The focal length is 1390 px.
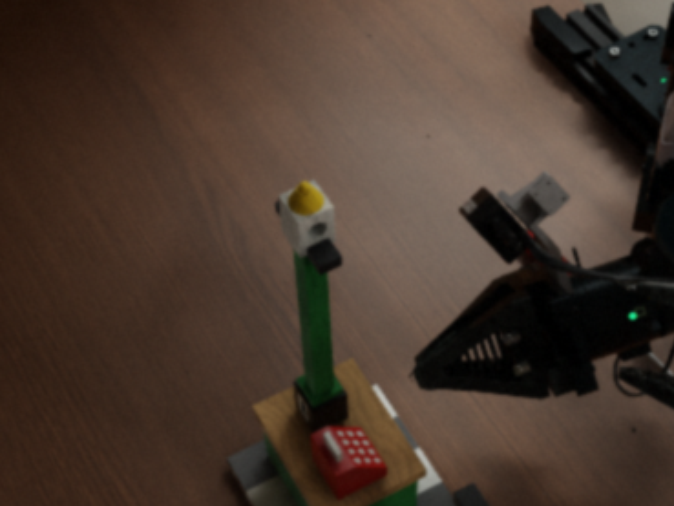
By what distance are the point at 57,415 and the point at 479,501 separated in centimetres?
34.1

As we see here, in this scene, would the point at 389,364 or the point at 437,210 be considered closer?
the point at 389,364

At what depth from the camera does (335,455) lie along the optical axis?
856 mm

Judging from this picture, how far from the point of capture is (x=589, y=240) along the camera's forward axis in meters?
1.08

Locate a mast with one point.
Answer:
(311, 253)

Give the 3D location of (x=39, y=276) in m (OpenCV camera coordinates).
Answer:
(-0.230, 0.018, 1.080)

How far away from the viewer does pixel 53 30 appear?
1.25 metres

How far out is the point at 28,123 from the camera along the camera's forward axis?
3.864 feet

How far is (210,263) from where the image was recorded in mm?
1083

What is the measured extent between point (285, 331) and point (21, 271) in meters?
0.21

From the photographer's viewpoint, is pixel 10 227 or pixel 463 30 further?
pixel 463 30

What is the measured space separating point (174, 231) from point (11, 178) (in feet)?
0.49

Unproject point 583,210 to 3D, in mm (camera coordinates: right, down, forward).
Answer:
(196, -33, 1103)

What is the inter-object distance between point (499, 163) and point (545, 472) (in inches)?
11.14

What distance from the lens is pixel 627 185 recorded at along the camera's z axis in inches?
43.99

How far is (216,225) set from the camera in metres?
1.10

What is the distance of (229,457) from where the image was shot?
968mm

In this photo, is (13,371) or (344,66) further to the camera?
(344,66)

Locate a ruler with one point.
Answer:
[466,495]
